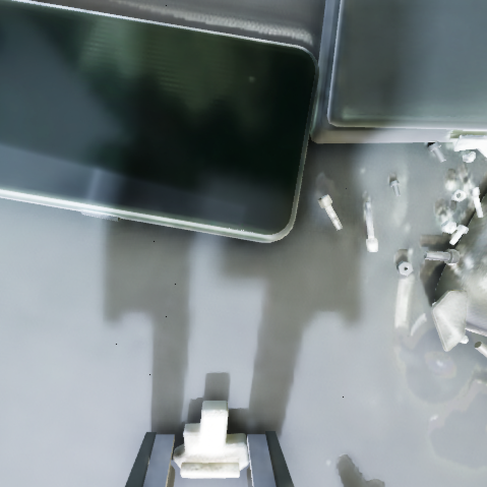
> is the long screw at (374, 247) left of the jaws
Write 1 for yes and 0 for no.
0
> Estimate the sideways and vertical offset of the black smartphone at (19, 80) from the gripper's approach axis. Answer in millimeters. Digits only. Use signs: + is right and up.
(-74, 151)
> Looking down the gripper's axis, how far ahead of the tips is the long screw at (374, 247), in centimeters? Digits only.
1.3
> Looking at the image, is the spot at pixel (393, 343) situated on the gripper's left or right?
right
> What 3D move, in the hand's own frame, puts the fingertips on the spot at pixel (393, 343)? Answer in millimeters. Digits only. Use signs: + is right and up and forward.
(80, 43, 13)
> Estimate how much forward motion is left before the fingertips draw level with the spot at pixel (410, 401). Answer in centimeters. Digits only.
0.9
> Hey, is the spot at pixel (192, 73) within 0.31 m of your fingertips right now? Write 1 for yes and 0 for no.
1
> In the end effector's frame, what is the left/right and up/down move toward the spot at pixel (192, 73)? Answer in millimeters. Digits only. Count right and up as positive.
(-7, 154)
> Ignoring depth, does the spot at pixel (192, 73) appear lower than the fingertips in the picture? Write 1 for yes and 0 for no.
0
